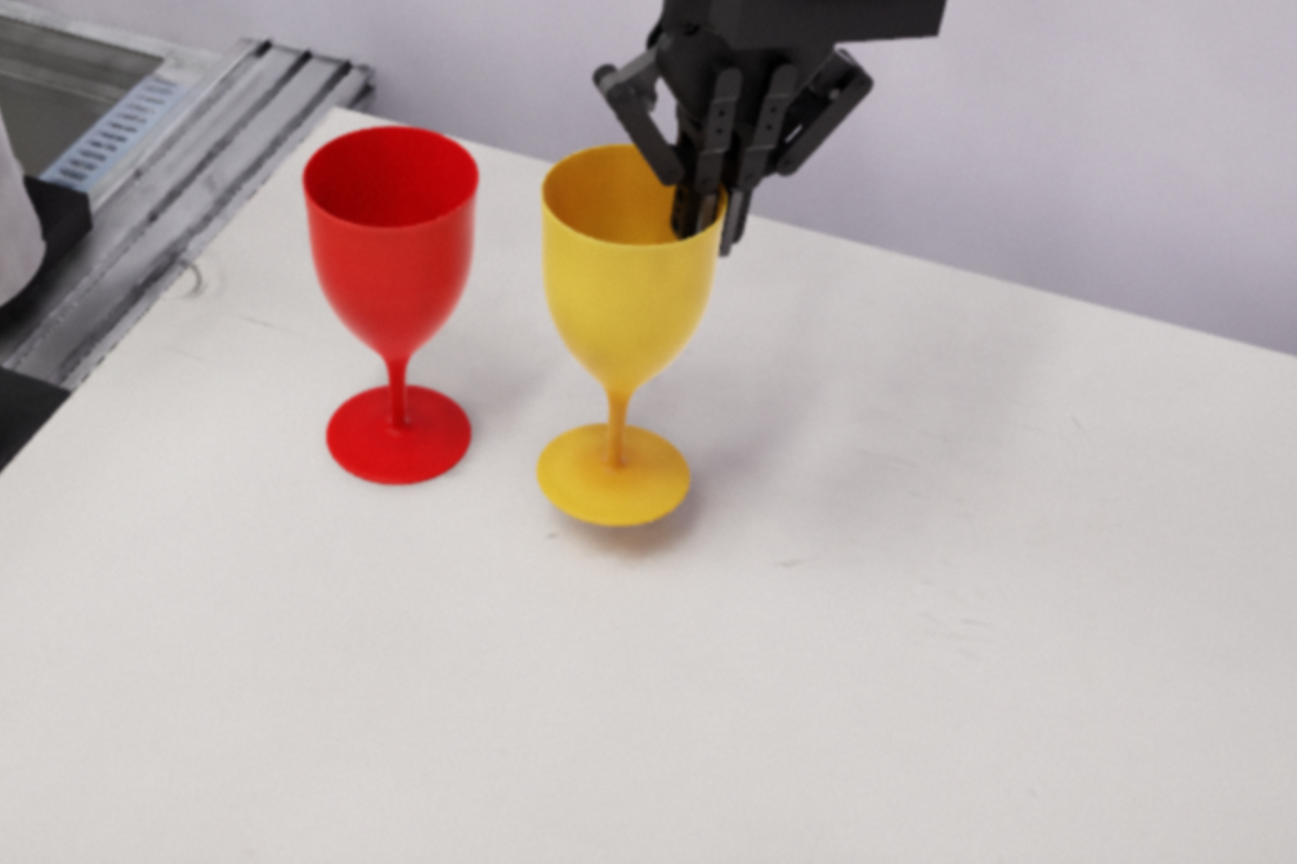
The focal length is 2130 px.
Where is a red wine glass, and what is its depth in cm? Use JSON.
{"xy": [378, 230], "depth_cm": 97.5}
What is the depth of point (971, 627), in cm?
100.6
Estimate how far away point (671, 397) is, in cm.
113.4
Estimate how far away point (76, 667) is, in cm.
98.6
